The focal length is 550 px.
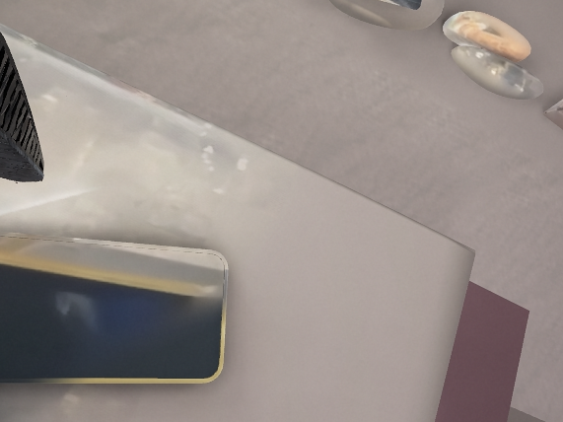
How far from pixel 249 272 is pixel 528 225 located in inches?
45.47

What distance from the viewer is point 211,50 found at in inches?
42.92

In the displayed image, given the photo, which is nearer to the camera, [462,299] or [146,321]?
[146,321]

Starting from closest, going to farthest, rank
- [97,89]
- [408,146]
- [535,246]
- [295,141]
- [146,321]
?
[146,321]
[97,89]
[295,141]
[408,146]
[535,246]

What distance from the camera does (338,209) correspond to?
0.358 m

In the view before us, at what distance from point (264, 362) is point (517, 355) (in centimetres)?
79.9

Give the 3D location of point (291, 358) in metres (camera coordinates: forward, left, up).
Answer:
(0.327, -0.006, -0.087)

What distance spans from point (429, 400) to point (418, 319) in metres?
0.051

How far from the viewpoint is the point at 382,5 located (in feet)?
3.933

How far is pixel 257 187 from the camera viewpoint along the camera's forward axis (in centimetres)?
34.0

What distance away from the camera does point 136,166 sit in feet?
1.031

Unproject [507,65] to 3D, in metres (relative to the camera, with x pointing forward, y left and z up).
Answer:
(1.338, -0.541, 0.349)

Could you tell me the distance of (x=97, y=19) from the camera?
1.016 meters

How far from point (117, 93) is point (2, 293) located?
12.6 centimetres

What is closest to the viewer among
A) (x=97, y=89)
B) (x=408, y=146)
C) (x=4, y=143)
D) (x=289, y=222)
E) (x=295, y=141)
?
(x=4, y=143)

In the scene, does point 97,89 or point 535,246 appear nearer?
point 97,89

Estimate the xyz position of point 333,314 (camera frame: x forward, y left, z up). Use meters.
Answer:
(0.342, -0.032, -0.064)

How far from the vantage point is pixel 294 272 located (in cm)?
33.8

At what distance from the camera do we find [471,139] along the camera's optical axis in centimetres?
129.7

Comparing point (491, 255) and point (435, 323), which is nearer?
point (435, 323)

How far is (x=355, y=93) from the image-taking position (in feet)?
3.934

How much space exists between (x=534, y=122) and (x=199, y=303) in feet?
4.273
